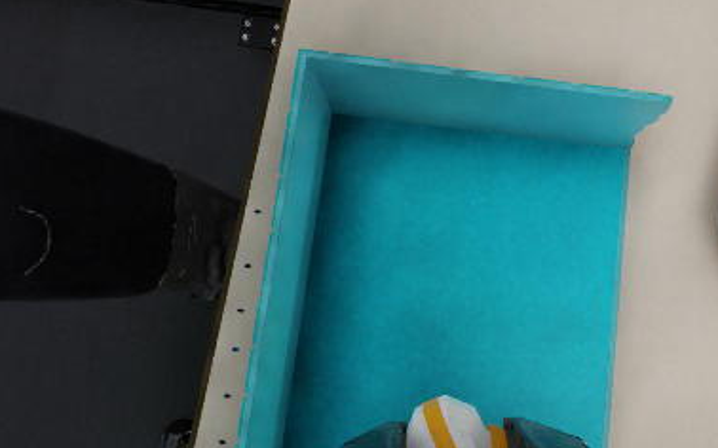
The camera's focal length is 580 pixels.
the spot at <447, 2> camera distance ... 15 centimetres
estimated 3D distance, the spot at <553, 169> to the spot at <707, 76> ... 5 centimetres
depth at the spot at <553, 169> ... 14 centimetres
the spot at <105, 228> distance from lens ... 32 centimetres
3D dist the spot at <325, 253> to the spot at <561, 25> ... 8 centimetres
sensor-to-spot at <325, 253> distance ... 14 centimetres
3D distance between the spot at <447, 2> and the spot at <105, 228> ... 24 centimetres
